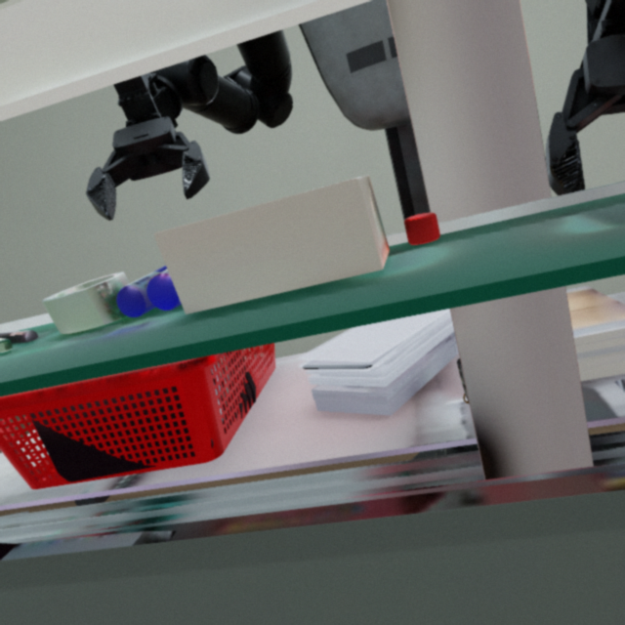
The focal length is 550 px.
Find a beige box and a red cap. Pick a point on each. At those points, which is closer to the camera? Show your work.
Beige box: at (211, 282), depth ≈ 26.1 cm
Red cap: at (420, 227), depth ≈ 29.4 cm
Compare the depths: 26.1 < 29.4
Answer: beige box
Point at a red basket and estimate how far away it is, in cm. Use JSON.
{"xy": [195, 408], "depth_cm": 45.2}
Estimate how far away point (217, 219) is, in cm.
25.0
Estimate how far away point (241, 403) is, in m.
0.546
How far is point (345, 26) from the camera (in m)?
0.712
